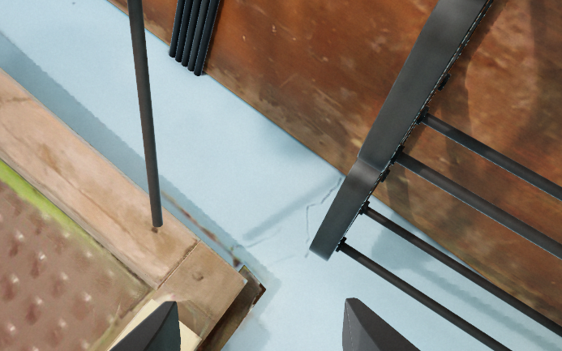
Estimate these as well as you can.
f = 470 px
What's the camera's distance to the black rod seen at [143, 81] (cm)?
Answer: around 34.7 centimeters
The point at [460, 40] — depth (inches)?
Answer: around 9.9 inches
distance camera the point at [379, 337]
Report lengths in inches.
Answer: around 3.4 inches
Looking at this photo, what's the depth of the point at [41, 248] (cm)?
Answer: around 45.1 centimeters
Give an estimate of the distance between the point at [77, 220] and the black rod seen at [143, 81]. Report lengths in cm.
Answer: around 19.6 centimeters
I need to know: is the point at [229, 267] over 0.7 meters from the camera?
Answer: no
